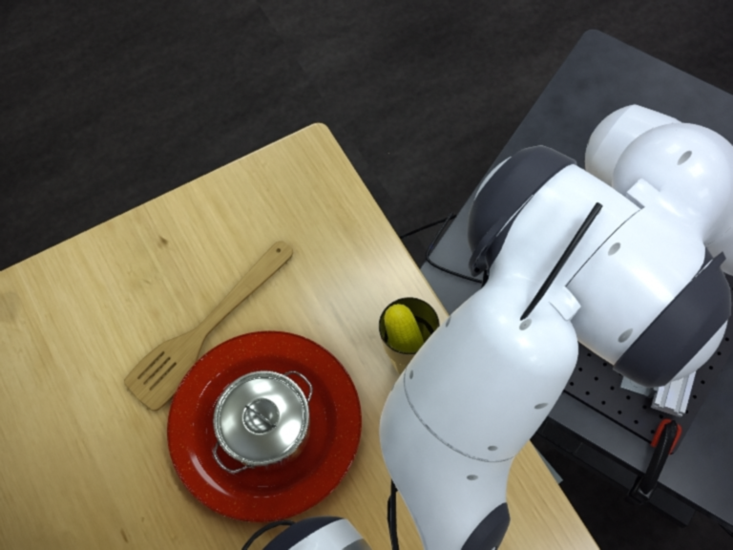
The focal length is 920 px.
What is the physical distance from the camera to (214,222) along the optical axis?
1.359 meters

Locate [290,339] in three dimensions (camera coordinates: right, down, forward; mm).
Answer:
(-103, 87, 1251)

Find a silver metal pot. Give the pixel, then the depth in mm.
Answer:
[278,466], 1181 mm

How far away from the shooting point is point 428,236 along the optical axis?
225.3 cm

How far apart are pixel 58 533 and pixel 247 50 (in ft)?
5.353

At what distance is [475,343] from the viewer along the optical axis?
2.156 ft

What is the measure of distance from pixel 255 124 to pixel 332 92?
0.731 ft

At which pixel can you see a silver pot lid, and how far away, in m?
(258, 406), 1.176 m

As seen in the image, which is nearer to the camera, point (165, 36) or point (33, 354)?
point (33, 354)

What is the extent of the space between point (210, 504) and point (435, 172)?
1336 mm

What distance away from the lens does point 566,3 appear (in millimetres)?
2515

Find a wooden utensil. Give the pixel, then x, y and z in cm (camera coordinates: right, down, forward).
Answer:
[178,349], at (-25.9, 10.3, 127.2)

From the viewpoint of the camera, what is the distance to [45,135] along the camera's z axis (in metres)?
2.441

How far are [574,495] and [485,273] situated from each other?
1.364m

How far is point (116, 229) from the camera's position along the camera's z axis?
1.364 meters

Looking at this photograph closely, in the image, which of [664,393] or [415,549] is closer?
[415,549]

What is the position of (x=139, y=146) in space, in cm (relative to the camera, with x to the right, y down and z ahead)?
(-59.3, -33.6, 240.9)

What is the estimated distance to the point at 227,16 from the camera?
256.6 cm

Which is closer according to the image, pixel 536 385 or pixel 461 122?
pixel 536 385

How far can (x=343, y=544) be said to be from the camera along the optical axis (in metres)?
0.847
